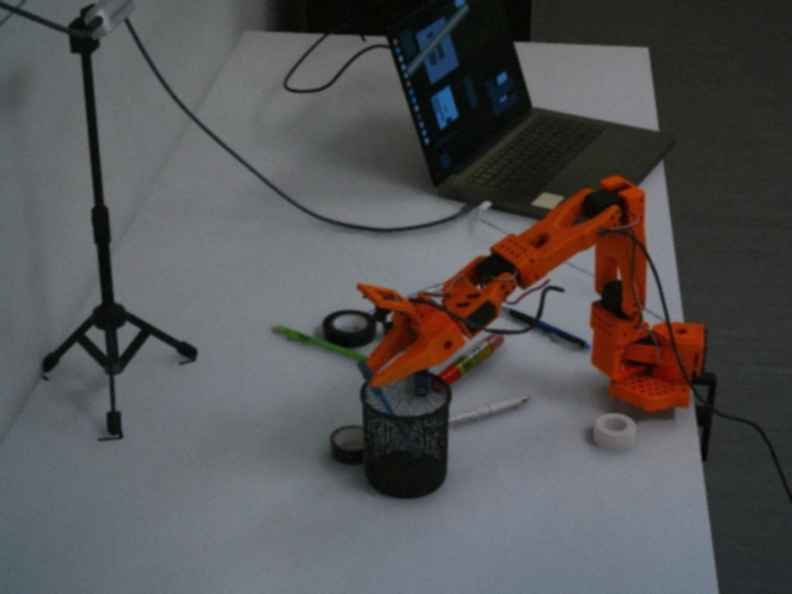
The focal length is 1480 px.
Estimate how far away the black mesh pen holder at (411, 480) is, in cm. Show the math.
Physical span ≈ 8.5 cm
Edge pixels: (362, 434), (447, 434)
Apparent span = 447 - 362 = 85 px
Depth = focal length × physical span / apparent span = 1480 × 8.5 / 85 = 148.0 cm
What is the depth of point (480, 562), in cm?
140.4
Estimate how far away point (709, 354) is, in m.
3.141
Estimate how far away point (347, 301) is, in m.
1.844
